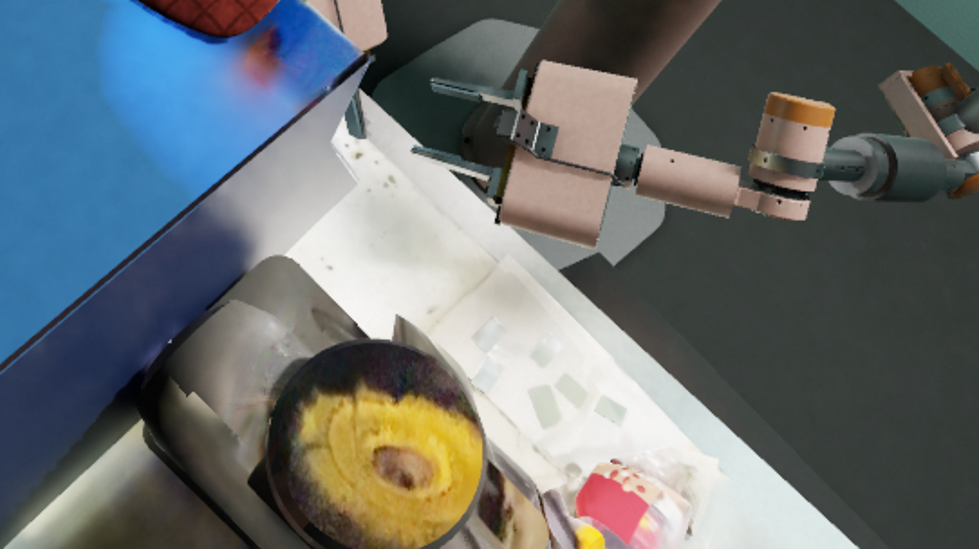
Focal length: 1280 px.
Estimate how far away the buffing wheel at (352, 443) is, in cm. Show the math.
Actual span ≈ 13.7 cm
Opposite edges: (265, 443), (485, 443)
Apparent span = 485 - 265 = 220 px
Distance = focal length × actual span / apparent span = 1280 × 13.7 / 220 = 79.7 cm
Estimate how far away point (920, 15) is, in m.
2.58
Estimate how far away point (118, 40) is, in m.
0.70
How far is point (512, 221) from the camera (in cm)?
105.8
